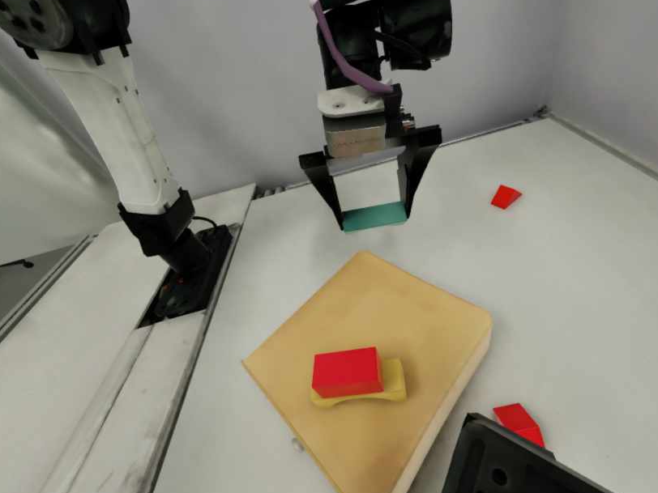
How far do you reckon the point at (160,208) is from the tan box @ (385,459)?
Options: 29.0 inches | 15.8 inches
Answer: 15.8 inches
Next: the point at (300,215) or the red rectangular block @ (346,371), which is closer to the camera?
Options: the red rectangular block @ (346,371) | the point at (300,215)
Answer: the red rectangular block @ (346,371)
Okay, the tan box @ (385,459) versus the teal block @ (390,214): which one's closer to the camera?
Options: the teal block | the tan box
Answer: the tan box
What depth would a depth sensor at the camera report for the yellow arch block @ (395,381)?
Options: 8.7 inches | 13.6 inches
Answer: 8.7 inches
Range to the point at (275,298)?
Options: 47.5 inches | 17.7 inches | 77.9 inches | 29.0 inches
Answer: 17.7 inches
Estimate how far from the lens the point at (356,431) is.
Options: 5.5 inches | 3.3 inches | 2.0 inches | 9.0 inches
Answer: 9.0 inches
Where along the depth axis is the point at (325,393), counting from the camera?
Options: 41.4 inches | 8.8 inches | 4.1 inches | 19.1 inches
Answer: 8.8 inches
